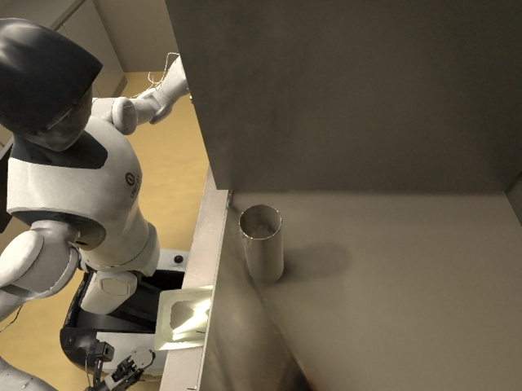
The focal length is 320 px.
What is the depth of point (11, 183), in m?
0.708
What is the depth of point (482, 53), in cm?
32.7
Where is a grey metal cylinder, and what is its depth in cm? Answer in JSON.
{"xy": [257, 227], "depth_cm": 40.7}
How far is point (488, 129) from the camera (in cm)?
40.1
